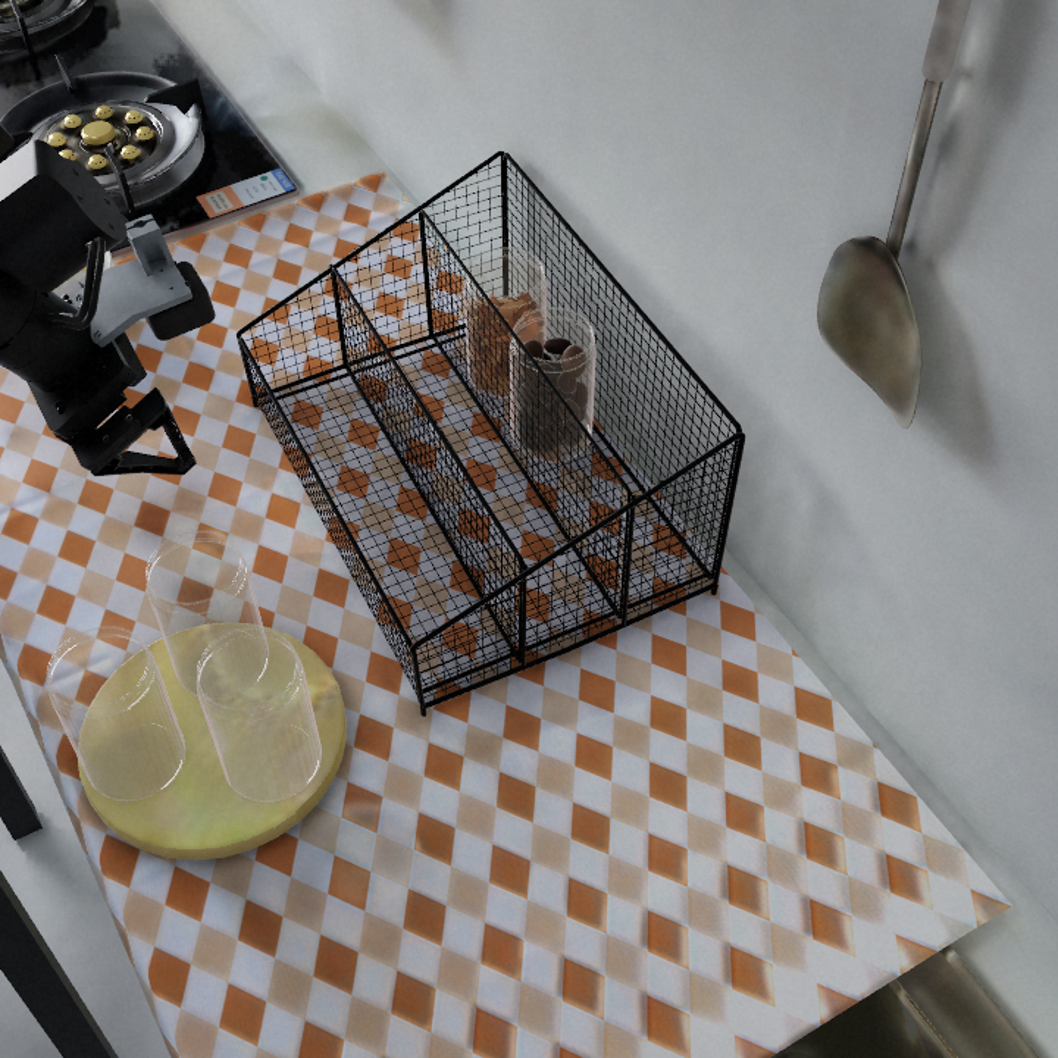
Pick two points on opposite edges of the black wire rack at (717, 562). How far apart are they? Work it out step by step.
Physical size ~ 34.0 cm
Opposite edges: (326, 524), (668, 339)
Size in the image = sqrt((668 - 326)**2 + (524 - 339)**2) = 389 px
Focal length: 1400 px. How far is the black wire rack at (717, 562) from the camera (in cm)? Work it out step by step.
Depth = focal length * physical size / size in the image = 1400 * 34.0 / 389 = 122.4 cm
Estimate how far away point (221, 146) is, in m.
1.722
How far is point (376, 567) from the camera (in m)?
1.275
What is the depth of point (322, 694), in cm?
118.2
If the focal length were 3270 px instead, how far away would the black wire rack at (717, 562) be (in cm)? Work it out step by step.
Depth = focal length * physical size / size in the image = 3270 * 34.0 / 389 = 285.8 cm
